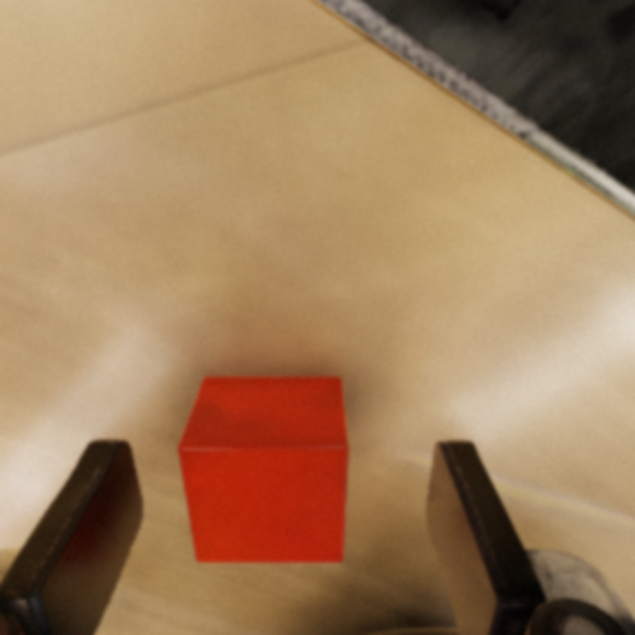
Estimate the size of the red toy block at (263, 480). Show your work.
True size ≈ 4.1 cm
Opposite edges: (263, 375), (263, 562)
Size in pixels = 562 - 375 = 187 px
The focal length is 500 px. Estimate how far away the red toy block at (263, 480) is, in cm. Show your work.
Depth = focal length * true size / size in pixels = 500 * 4.1 / 187 = 11.0 cm
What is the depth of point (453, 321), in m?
0.11
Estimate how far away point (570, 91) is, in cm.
85.5
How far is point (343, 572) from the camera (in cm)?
15.2
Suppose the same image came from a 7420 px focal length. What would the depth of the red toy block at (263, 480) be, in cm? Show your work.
Depth = focal length * true size / size in pixels = 7420 * 4.1 / 187 = 162.7 cm
